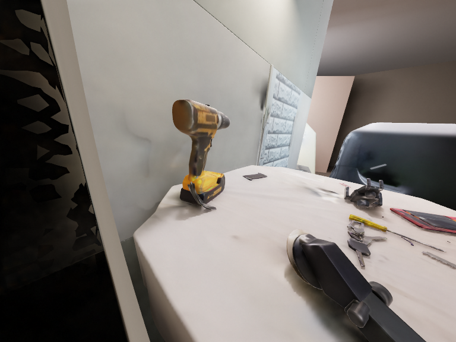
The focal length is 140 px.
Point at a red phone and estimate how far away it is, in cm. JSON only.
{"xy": [414, 218], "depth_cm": 31.7}
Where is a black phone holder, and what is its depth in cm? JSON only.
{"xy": [374, 198], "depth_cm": 34.2}
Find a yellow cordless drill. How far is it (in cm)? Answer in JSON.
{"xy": [193, 125], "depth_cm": 25.4}
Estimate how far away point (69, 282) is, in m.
0.267
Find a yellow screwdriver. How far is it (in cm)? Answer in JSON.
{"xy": [352, 217], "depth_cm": 30.2}
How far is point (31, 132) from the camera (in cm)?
22.2
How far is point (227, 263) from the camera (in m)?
0.188
